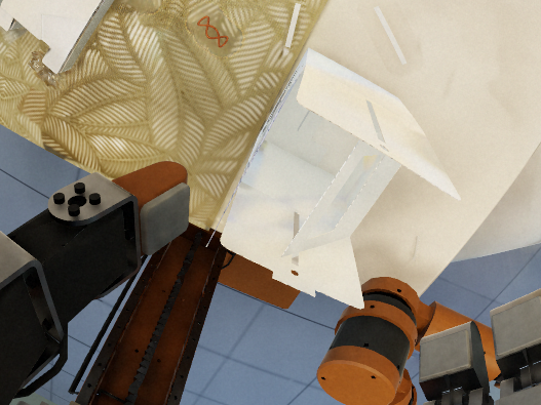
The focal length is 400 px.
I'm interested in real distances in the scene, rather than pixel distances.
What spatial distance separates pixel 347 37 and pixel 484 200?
0.770ft

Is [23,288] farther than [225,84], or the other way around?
[225,84]

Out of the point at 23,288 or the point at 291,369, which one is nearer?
the point at 23,288

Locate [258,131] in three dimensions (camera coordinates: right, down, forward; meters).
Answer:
(-0.012, -0.070, 0.393)

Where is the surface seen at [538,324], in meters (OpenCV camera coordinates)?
(0.116, 0.056, 0.144)

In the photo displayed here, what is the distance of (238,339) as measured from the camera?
5.259 feet

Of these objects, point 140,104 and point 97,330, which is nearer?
point 140,104

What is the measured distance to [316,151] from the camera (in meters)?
0.393

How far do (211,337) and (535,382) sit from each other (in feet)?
5.245

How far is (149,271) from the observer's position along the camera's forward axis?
718mm

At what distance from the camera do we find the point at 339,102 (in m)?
0.215

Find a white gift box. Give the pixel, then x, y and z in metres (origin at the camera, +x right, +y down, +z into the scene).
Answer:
(361,128), at (0.045, -0.036, 0.194)

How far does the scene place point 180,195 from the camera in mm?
146

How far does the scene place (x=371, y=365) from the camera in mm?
273

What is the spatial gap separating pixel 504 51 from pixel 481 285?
1.257m

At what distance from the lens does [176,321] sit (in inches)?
27.56

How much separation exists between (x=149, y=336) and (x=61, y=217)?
600 millimetres

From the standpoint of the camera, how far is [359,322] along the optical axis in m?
0.312
